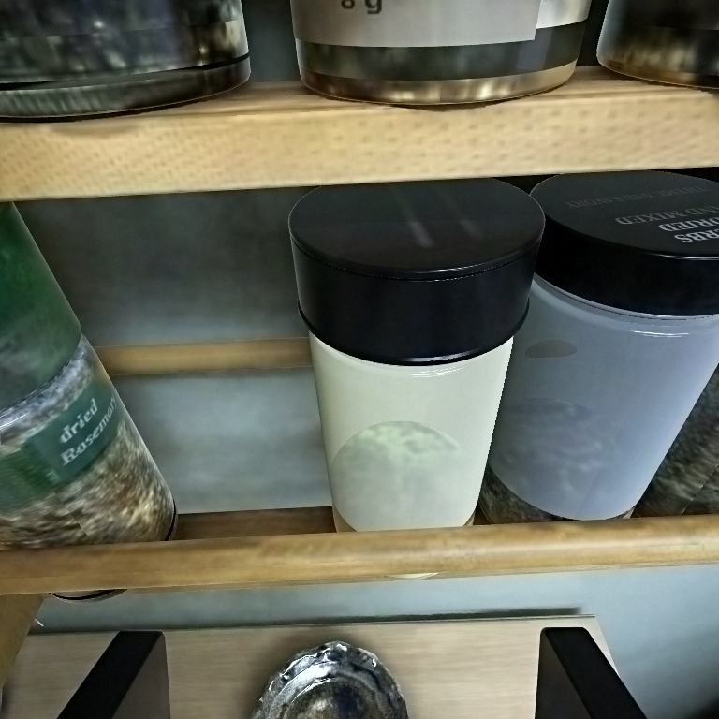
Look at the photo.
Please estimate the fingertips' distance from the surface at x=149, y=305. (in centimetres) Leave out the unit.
12.6
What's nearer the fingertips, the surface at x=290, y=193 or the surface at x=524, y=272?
surface at x=524, y=272
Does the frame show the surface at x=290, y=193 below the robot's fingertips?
no
